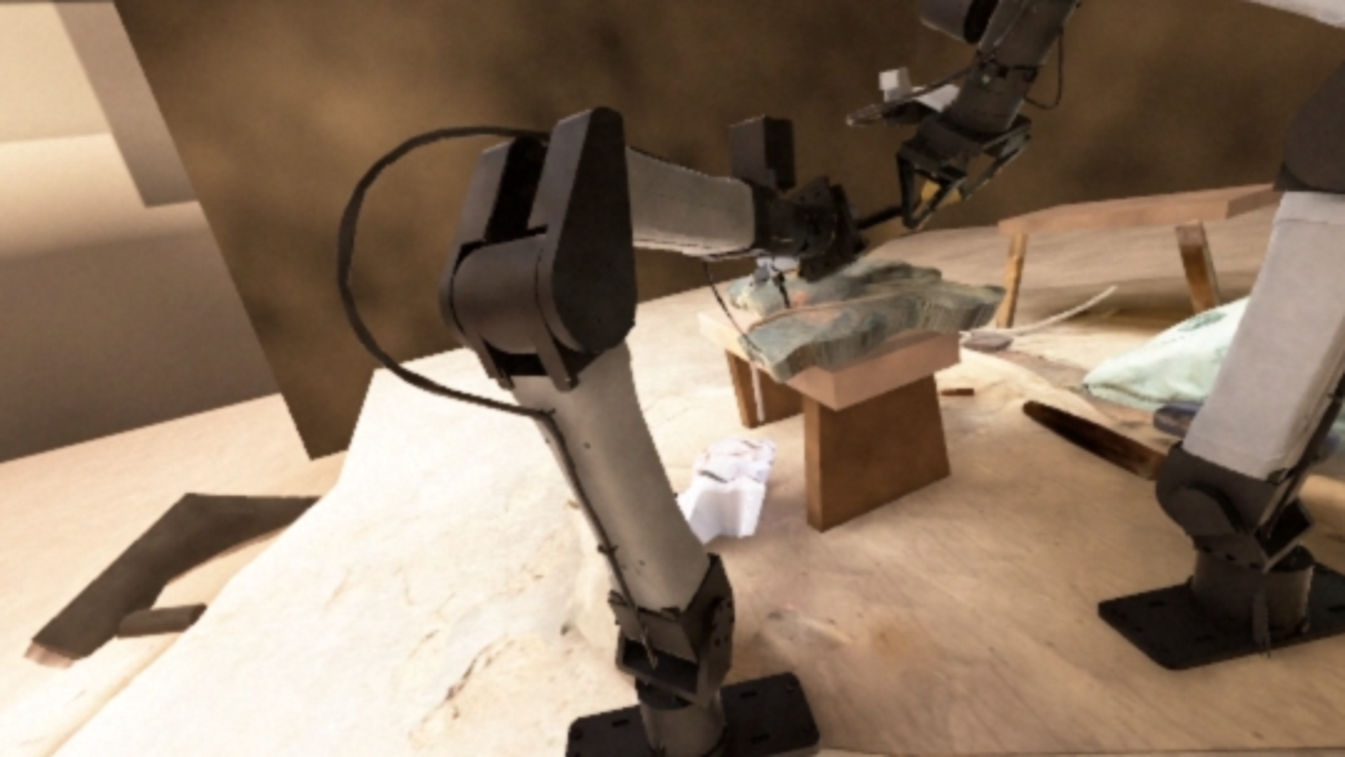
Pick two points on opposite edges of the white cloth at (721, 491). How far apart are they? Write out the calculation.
Actual size ≈ 14.6 cm
Opposite edges: (708, 540), (737, 438)
Size in the image = sqrt((737 - 708)^2 + (540 - 438)^2) = 106 px
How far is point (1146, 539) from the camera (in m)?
0.536
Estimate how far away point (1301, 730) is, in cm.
34.7
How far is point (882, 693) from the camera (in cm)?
42.8
